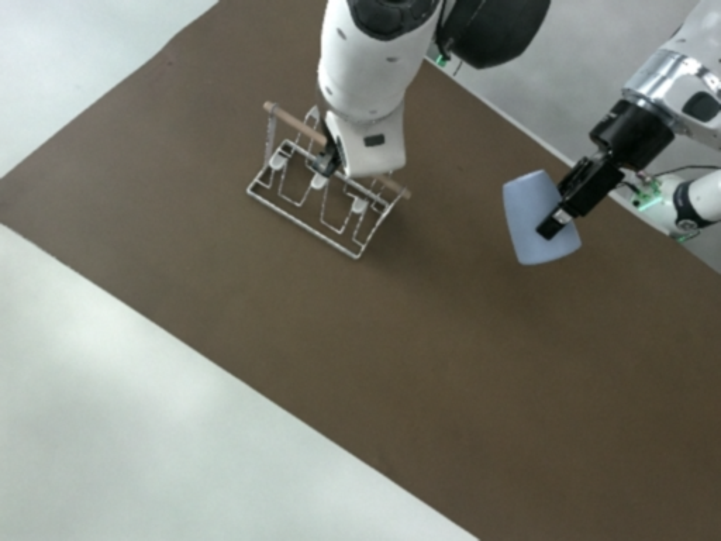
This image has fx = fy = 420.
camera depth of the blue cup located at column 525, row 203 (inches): 20.2
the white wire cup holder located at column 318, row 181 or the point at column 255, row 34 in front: white wire cup holder located at column 318, row 181
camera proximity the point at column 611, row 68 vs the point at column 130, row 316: point at column 130, row 316
